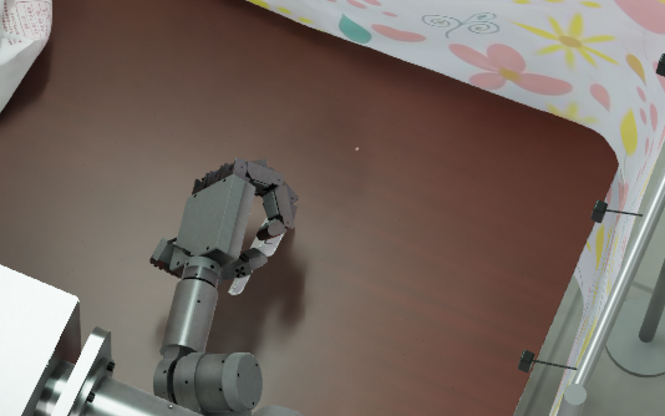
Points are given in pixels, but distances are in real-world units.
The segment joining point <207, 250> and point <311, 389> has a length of 0.28m.
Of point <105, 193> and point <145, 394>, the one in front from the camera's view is point <145, 394>.
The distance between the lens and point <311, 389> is 4.45m.
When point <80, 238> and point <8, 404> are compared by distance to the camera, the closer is point <8, 404>.
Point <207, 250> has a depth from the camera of 4.26m.
